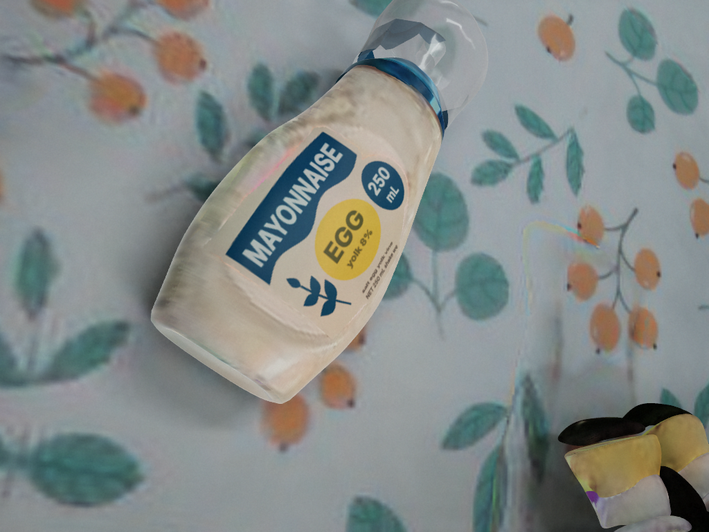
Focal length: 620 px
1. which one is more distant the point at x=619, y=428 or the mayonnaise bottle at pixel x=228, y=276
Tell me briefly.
Farther: the point at x=619, y=428
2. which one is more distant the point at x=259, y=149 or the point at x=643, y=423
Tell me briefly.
Farther: the point at x=643, y=423
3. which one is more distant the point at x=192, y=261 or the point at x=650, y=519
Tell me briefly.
Farther: the point at x=650, y=519
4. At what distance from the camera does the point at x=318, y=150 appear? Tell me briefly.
20.7 cm from the camera.
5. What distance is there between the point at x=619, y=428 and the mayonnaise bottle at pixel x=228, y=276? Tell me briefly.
Around 16.7 cm, point to point.
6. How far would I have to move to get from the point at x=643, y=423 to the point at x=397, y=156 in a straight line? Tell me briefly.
Best guess: 15.8 cm.
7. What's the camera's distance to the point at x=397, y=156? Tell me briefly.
The camera is 21.7 cm from the point at x=397, y=156.
